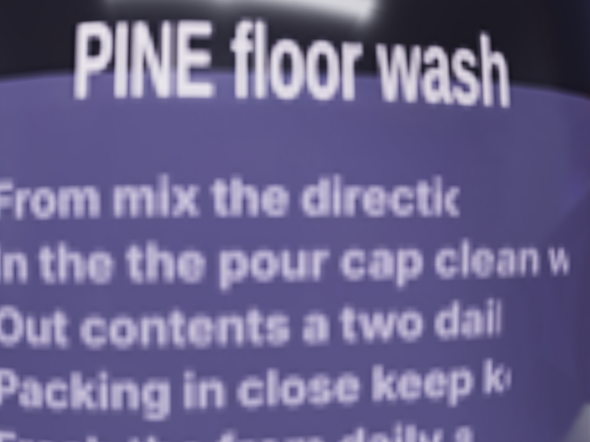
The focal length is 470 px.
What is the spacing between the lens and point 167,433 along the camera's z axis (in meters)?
0.036

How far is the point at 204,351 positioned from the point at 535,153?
31 mm

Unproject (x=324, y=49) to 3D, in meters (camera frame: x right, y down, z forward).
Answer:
(0.002, -0.013, 0.036)

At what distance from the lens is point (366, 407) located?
3.7 cm

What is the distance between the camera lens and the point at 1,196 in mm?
37

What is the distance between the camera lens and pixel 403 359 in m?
0.037

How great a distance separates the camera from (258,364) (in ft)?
0.118

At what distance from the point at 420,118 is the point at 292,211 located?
0.013m

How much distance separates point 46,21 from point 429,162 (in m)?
0.032

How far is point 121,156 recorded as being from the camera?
0.115 feet

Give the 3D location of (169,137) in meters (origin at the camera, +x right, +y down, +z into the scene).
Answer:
(-0.009, -0.006, 0.035)

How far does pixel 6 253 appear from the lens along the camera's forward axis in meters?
0.037

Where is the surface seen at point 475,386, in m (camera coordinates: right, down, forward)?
(0.015, 0.014, 0.038)

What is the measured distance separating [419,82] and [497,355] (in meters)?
0.023

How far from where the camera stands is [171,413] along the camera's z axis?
1.40 inches

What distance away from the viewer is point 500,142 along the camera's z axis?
38 mm
